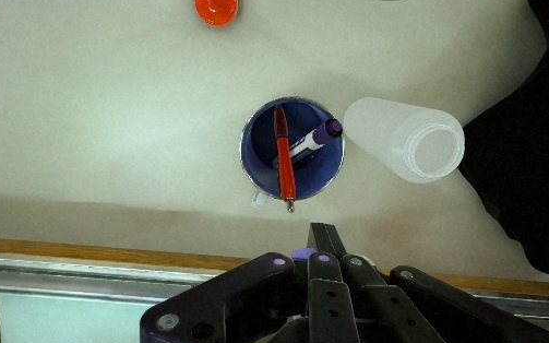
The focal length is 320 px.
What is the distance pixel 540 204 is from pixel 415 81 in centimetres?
18.1

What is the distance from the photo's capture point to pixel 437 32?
349mm

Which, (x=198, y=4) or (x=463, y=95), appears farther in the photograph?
(x=463, y=95)

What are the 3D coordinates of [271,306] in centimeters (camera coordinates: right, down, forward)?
(-0.1, 5.2, 11.8)

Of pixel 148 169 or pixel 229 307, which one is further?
pixel 148 169

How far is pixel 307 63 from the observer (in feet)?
1.164

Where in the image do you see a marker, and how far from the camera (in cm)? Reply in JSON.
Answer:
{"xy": [303, 145], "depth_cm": 30.5}

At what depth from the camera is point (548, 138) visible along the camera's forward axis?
31.9 centimetres

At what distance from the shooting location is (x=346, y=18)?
343 mm

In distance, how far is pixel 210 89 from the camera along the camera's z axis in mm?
360

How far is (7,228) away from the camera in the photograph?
1.321 feet

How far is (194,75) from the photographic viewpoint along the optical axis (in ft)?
1.167

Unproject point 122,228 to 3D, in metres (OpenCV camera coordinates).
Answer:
(-0.198, 0.075, 0.406)

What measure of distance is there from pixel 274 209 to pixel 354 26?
22.5cm

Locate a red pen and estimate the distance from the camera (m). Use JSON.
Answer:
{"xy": [282, 140], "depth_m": 0.325}

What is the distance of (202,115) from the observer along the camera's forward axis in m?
0.368

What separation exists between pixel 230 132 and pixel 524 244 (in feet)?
1.193

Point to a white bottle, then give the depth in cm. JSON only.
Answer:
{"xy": [408, 130], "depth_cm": 22.0}

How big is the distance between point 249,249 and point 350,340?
35.1 cm

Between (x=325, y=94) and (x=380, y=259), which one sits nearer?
(x=325, y=94)
